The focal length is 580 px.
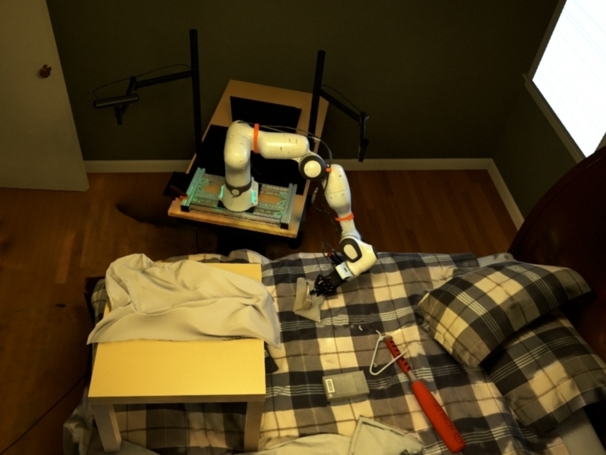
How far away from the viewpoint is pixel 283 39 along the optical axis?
3.487 metres

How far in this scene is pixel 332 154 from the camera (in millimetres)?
4185

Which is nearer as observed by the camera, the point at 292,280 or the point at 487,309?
the point at 487,309

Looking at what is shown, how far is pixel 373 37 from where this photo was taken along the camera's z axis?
354.8 centimetres

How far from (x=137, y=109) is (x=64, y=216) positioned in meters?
0.828

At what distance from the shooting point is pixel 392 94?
3.868m

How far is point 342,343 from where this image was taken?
8.312 feet

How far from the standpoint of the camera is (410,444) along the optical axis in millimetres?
2237

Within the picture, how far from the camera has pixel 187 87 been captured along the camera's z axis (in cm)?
364.7

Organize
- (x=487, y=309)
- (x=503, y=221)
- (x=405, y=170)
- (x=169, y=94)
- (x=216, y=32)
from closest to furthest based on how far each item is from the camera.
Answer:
(x=487, y=309) < (x=216, y=32) < (x=169, y=94) < (x=503, y=221) < (x=405, y=170)

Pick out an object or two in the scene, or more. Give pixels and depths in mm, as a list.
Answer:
- grey box [356, 386]: 2372 mm
- folded cloth [305, 285]: 2697 mm
- crumpled off-white cloth [189, 303]: 2030 mm
- plaid pillow [464, 315]: 2440 mm
- side table [189, 367]: 1899 mm

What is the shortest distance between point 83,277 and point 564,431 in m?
2.626

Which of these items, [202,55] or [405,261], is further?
[202,55]

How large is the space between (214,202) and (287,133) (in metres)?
0.530

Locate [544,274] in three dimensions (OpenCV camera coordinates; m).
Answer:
(1.046, 0.202, 2.521)

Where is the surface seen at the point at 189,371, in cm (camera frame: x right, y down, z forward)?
(-36.9, 46.9, 188.9)

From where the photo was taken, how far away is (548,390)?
2.328 metres

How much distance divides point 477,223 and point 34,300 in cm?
286.2
